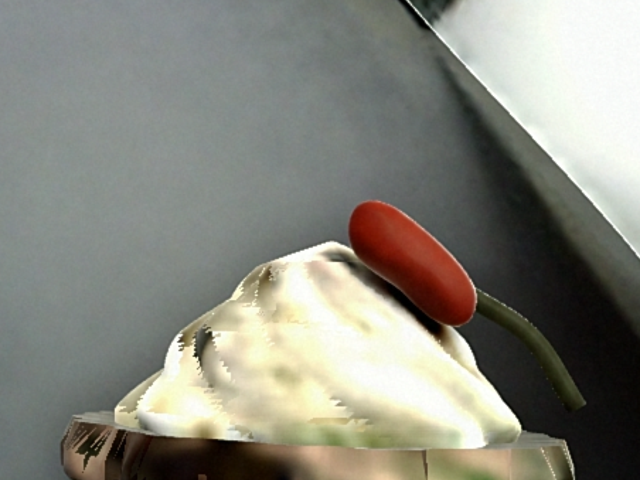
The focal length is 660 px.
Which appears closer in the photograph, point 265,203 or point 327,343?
point 327,343

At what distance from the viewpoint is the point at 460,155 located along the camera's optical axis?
0.449 ft

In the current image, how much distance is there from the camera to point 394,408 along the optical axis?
63 mm

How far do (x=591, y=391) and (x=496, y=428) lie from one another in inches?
2.47

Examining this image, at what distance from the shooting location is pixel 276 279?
76mm

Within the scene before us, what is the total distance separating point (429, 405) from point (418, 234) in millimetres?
18

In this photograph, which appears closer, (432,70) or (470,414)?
(470,414)

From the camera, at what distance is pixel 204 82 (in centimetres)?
13.1

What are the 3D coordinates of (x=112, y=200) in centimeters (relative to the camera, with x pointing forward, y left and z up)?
(11.9, 3.8, 0.7)

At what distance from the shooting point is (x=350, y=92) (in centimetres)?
13.7

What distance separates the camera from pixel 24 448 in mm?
102

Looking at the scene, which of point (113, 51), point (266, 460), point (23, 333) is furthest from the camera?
point (113, 51)

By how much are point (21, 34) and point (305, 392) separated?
10.2 cm

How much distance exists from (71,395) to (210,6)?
0.273 feet

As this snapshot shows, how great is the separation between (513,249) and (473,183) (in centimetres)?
1.6

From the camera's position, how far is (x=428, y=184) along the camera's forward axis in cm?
13.3

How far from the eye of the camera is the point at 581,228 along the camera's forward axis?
0.136 m

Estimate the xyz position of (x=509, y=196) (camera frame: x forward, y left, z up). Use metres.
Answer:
(0.135, -0.039, 0.009)

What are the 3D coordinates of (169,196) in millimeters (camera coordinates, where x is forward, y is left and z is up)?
(121, 28, 8)

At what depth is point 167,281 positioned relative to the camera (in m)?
0.116

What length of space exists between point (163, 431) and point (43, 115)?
81 millimetres

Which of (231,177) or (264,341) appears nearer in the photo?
(264,341)

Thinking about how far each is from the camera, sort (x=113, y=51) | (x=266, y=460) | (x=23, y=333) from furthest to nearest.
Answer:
(x=113, y=51) → (x=23, y=333) → (x=266, y=460)
